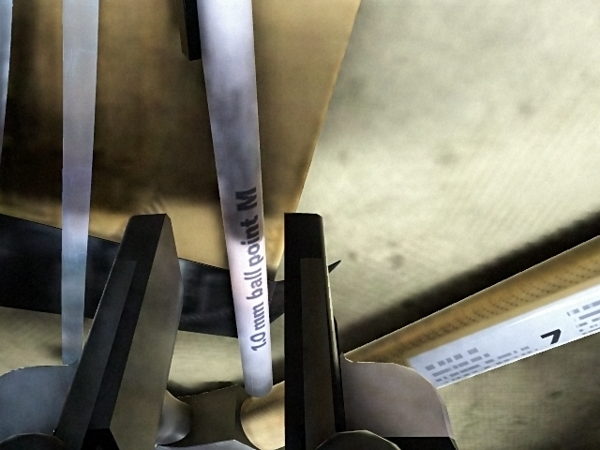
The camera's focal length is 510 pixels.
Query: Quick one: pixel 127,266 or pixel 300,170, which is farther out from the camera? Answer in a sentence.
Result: Pixel 300,170 sits farther back.
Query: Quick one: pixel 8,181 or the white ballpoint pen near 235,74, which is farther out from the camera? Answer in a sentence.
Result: My answer is pixel 8,181.
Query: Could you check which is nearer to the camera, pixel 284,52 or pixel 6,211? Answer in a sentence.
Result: Pixel 284,52 is closer to the camera.
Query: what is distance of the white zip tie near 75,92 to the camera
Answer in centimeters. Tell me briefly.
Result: 8.7 cm.
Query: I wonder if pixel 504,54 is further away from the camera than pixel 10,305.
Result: nope
